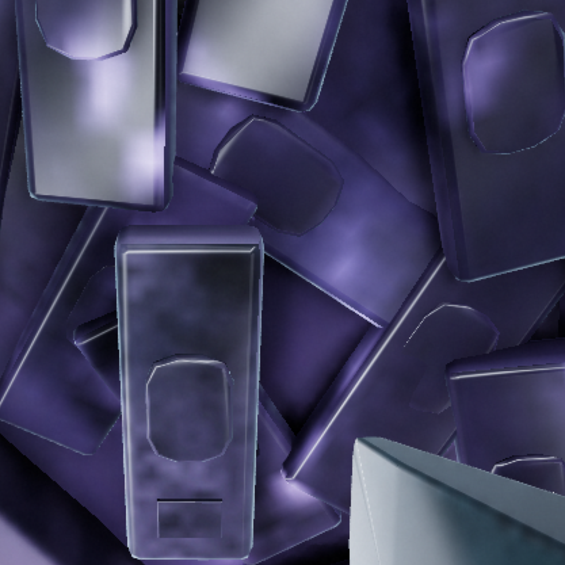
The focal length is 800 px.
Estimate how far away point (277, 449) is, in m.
0.106
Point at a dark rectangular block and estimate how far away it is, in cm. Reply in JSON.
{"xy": [209, 453], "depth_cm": 9.4}
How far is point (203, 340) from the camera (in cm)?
8.9
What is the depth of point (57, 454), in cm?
11.3
